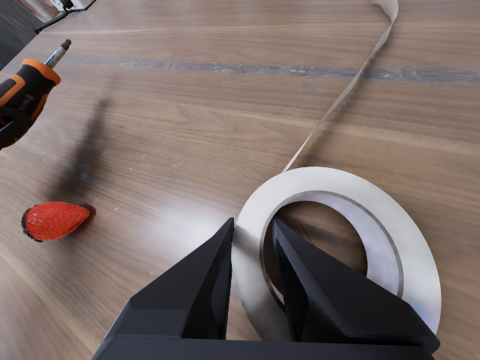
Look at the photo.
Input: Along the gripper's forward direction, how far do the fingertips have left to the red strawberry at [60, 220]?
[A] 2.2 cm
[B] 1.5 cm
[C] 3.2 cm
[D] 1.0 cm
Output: C
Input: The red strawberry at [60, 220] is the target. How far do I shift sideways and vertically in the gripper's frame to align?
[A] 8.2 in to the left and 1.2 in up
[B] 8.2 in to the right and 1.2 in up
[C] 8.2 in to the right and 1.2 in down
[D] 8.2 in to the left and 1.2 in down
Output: D
